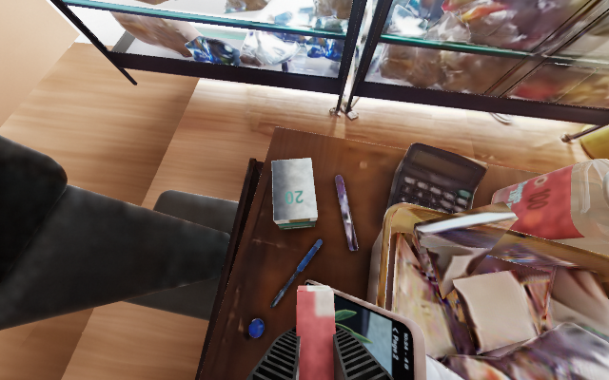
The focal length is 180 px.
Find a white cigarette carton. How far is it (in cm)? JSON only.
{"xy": [294, 208], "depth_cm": 23.6}
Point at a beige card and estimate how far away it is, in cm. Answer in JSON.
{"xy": [489, 313], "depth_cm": 17.9}
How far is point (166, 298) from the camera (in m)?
0.696
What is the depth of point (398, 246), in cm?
20.8
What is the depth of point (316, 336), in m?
0.111
